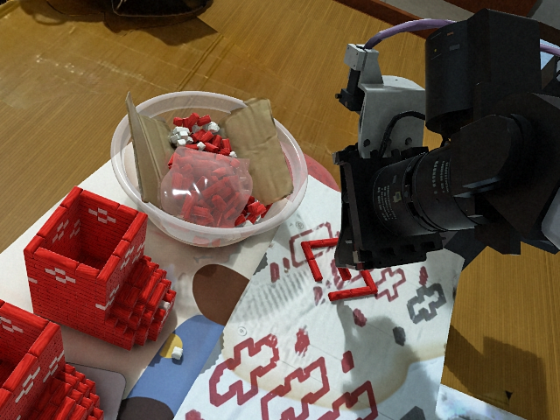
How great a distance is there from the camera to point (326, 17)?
1.559 metres

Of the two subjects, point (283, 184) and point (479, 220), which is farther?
point (283, 184)

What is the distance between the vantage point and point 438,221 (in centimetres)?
33.8

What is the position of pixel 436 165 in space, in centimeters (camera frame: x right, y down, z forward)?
(9.8, -2.8, 32.5)

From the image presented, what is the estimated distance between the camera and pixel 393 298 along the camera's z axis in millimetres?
535

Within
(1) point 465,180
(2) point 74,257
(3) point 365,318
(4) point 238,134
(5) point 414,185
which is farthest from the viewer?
(4) point 238,134

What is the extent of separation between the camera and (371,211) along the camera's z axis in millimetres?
391

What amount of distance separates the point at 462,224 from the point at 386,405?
0.697ft

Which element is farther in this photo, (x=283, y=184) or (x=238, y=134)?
(x=238, y=134)

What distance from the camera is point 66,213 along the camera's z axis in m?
0.395

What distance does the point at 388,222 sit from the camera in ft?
1.249

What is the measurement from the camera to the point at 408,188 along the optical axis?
348 mm

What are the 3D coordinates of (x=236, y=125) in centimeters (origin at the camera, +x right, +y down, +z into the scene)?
(-4.7, -9.2, 56.4)

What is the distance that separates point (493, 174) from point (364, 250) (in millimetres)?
163

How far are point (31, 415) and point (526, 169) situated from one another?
328 millimetres

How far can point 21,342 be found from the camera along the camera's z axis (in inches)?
13.83

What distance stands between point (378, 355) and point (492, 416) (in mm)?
454

